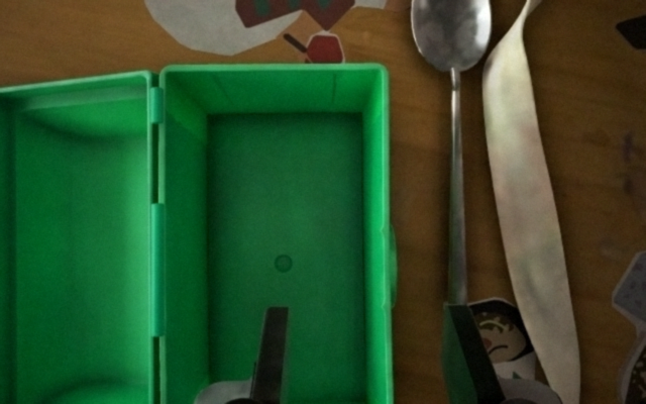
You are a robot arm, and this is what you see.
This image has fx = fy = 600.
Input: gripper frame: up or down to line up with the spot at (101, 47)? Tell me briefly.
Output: The gripper should go up.
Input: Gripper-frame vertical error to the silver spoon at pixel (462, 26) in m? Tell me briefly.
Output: 0.064 m up.
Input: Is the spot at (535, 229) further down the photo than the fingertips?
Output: No.
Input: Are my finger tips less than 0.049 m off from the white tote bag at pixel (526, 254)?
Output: No.
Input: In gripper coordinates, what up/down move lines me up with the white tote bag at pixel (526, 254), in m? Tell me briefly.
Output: It's 0.023 m down.
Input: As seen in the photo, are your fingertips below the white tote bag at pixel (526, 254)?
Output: Yes.
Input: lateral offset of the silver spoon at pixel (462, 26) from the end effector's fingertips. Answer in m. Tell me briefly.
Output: 0.049 m right, roughly.
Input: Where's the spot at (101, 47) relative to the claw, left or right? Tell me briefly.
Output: I'd say left.
